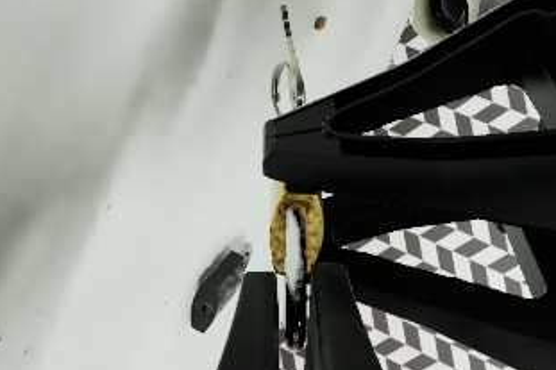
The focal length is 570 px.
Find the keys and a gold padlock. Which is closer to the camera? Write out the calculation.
Keys: pixel (295, 75), depth ≈ 13.8 cm
Gold padlock: pixel (286, 211), depth ≈ 11.3 cm
Depths: 11.3 < 13.8
Answer: gold padlock
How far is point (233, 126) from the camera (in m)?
0.235
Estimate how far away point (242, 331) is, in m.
0.086
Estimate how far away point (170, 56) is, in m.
0.161
